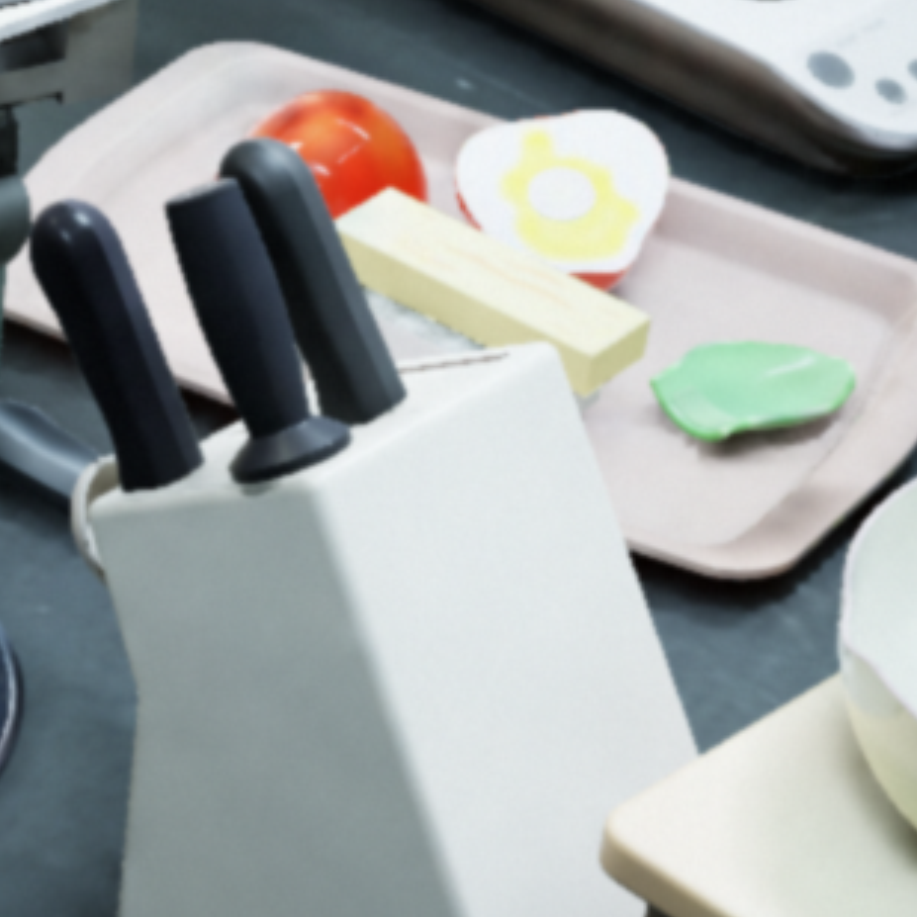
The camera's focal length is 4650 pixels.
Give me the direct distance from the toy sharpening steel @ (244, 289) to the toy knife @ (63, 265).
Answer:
Approx. 40 mm
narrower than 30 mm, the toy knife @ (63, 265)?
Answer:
Yes
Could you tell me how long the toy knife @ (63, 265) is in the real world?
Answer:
Approx. 57 mm
